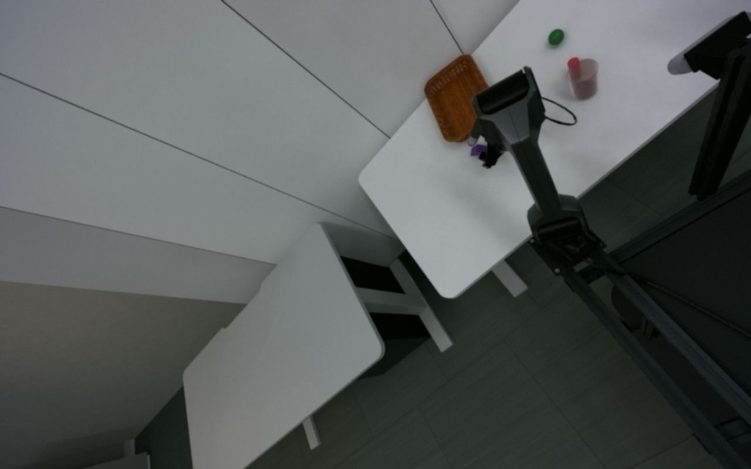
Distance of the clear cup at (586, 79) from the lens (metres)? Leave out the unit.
0.87

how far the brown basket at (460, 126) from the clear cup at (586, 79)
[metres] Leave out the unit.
0.37

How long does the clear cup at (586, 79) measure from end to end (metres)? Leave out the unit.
0.11

